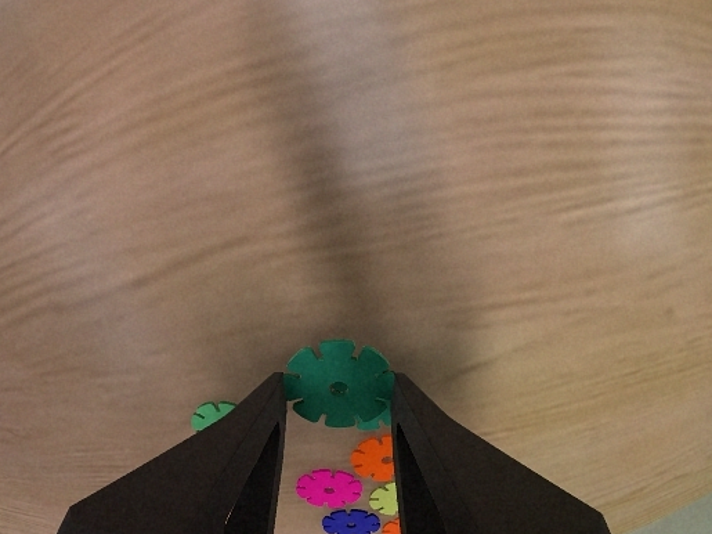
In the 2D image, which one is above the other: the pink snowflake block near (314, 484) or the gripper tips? In the 2D image, the gripper tips are above the pink snowflake block near (314, 484).
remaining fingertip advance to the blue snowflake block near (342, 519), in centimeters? 2.6 cm or so.
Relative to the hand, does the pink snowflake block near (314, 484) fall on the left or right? Left!
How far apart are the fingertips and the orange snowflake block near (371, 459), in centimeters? Around 7.2 cm to the orange snowflake block near (371, 459).
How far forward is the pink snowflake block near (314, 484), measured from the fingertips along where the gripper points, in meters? The pink snowflake block near (314, 484) is 0.026 m ahead.
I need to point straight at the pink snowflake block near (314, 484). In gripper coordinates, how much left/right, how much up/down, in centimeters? To center the pink snowflake block near (314, 484) on the tool axis, the gripper moves 1.2 cm left and 8.6 cm down.
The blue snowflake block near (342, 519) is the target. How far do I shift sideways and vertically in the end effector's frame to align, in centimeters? The in-plane displacement from the gripper axis to the blue snowflake block near (342, 519) amounts to 0.2 cm right and 12.0 cm down.
